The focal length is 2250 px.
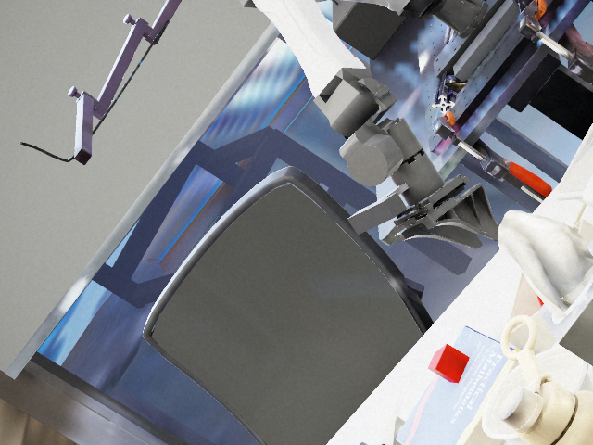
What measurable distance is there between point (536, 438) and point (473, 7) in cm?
122.3

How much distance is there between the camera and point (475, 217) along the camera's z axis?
296.6cm

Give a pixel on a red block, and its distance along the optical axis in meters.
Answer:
(453, 360), 3.000 meters

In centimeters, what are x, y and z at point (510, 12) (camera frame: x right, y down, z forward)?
(31.0, -30.5, 327.4)

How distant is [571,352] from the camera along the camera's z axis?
2.687 meters

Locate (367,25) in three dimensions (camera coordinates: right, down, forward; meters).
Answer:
(0.122, -0.339, 3.883)

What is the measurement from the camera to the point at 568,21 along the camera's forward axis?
314.2 cm

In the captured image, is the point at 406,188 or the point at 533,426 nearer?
the point at 533,426

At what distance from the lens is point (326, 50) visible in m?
2.972

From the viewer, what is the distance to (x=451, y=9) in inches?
130.52

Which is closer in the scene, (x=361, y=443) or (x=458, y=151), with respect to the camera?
(x=361, y=443)

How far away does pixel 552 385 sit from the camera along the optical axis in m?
2.230

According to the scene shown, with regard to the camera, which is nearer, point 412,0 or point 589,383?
point 589,383

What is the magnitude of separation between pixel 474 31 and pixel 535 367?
1.141 metres

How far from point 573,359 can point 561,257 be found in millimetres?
184

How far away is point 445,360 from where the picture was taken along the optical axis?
2.995 metres

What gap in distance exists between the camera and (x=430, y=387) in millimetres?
3080

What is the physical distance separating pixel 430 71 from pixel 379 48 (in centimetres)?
39.5
